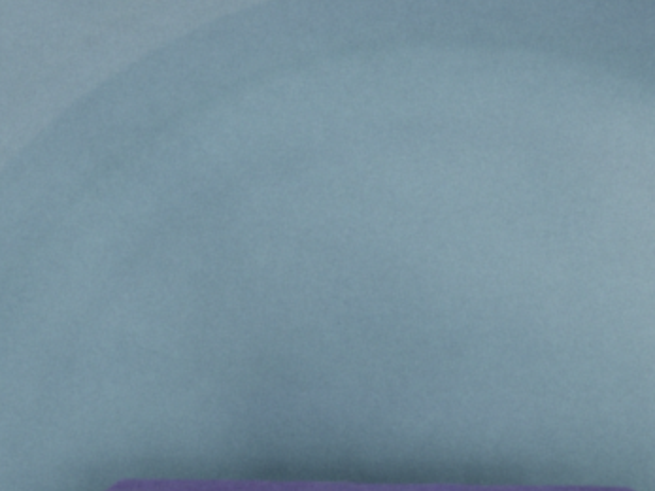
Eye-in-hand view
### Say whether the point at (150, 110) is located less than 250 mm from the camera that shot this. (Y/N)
Y

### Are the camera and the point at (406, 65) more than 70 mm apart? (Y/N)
Y

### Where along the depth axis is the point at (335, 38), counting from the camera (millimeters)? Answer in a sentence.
The point at (335, 38) sits 131 mm from the camera.

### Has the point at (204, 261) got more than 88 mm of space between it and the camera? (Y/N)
Y

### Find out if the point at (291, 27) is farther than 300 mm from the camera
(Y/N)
N

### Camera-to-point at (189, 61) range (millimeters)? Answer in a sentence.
Measured from the camera, the point at (189, 61) is 131 mm away.

